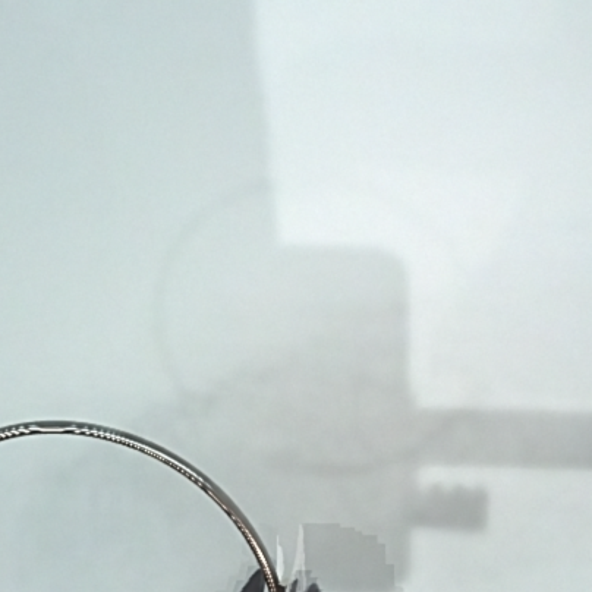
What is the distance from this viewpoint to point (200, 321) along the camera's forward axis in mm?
141

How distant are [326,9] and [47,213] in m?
0.054

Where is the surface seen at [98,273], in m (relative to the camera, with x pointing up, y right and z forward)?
(0.003, -0.032, 0.141)

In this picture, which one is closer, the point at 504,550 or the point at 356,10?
the point at 356,10

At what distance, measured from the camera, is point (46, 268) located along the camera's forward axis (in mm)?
142

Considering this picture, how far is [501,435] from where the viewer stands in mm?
139

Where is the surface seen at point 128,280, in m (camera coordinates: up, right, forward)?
(0.002, -0.027, 0.141)

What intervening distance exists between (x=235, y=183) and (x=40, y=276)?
3.7 cm

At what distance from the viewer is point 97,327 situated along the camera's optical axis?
0.473 ft

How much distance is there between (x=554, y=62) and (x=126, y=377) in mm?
84

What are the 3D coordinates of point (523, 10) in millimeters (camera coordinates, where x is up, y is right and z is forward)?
(39, 32, 121)

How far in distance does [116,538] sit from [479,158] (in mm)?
94

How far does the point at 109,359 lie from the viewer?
146 mm

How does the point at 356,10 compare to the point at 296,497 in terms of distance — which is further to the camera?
the point at 296,497

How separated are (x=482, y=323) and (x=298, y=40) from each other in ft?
0.167

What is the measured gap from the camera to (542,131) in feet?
0.411

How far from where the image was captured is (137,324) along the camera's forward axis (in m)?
0.143

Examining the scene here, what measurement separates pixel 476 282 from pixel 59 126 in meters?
0.069

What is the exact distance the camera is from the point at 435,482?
14.3 centimetres

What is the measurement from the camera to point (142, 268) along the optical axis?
140 mm
